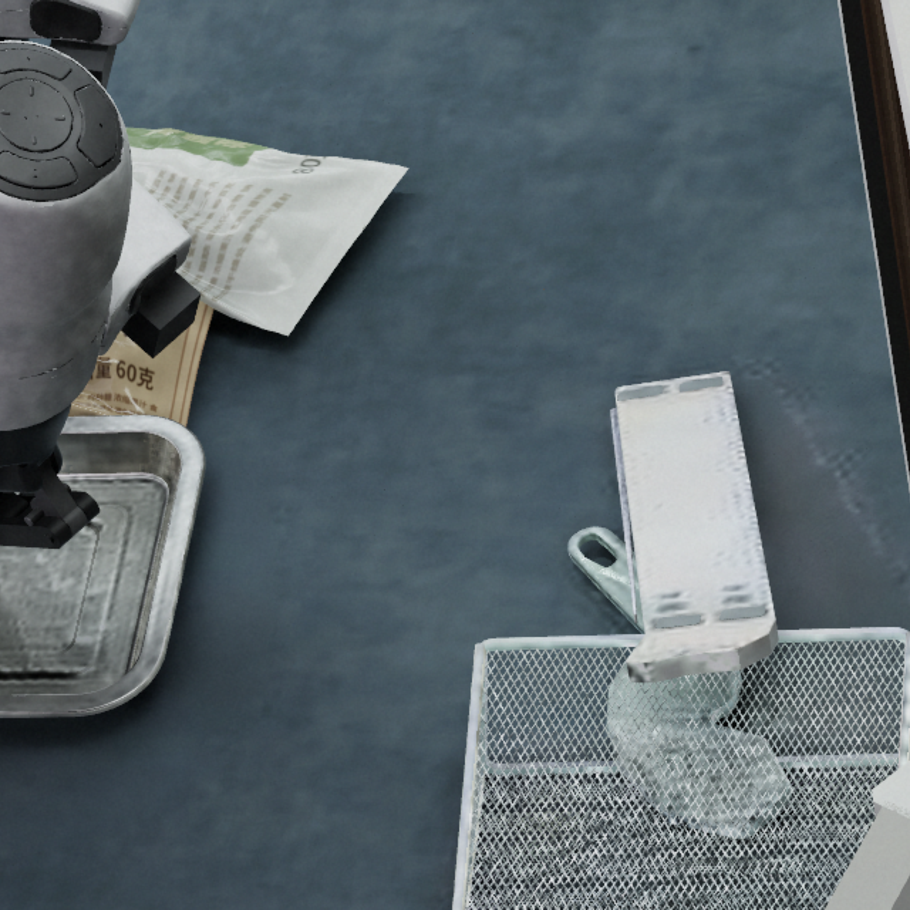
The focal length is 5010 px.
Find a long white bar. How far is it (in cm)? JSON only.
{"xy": [707, 606], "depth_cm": 209.2}
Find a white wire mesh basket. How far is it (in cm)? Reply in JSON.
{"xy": [478, 754], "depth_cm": 214.2}
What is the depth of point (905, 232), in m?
1.227
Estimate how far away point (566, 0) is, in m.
2.505
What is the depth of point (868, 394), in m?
2.284
